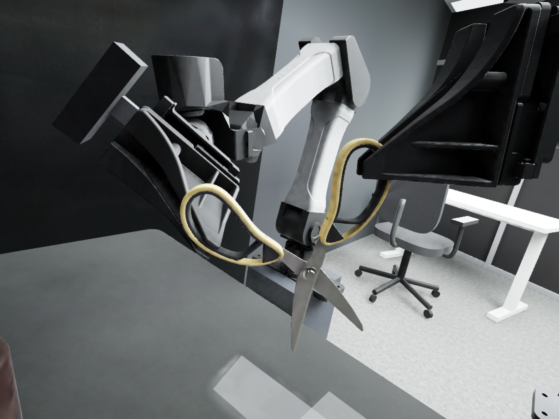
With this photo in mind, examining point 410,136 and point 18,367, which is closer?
point 410,136

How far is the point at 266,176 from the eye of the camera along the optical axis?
1934mm

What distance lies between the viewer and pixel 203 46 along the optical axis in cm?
136.2

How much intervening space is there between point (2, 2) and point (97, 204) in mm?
674

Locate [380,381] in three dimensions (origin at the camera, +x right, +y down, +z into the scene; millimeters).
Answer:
(126, 216, 386)

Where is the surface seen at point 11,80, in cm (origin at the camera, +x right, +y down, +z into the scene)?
(-81.5, -39.2, 93.3)

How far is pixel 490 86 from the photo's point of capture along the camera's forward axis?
0.180m

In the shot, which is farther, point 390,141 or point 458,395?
point 458,395

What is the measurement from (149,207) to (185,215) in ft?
4.284

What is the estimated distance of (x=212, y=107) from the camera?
1.110ft

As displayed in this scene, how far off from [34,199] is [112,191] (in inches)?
10.07

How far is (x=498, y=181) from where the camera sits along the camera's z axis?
193mm

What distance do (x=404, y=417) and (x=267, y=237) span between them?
0.933 ft

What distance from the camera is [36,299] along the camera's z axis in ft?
1.410

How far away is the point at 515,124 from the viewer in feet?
0.593

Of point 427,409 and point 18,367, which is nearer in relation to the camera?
point 18,367

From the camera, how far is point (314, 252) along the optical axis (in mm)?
226

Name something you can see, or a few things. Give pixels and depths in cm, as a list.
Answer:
- yellow handled scissors (328, 233): 22.1 cm
